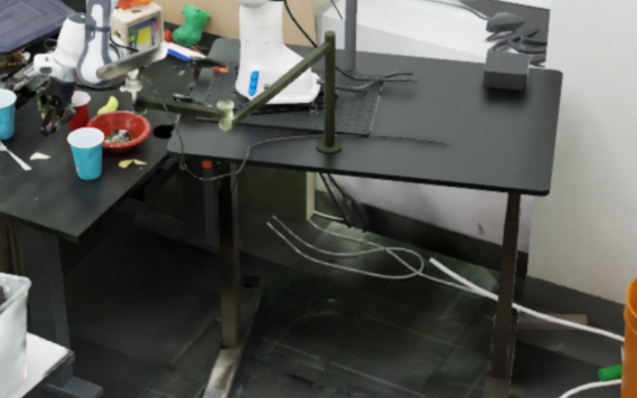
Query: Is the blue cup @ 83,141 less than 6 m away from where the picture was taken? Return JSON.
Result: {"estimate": true}
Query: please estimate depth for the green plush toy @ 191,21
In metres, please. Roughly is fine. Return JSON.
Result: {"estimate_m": 5.1}
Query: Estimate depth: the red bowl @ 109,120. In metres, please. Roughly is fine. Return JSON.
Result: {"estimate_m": 4.7}
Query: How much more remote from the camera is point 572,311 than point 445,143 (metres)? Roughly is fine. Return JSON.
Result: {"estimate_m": 0.9}
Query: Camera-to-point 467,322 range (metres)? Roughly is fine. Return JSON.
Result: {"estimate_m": 5.3}
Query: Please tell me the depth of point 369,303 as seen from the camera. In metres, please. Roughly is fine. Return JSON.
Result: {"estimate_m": 5.3}
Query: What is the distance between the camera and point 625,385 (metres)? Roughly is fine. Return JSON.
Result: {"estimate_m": 4.9}
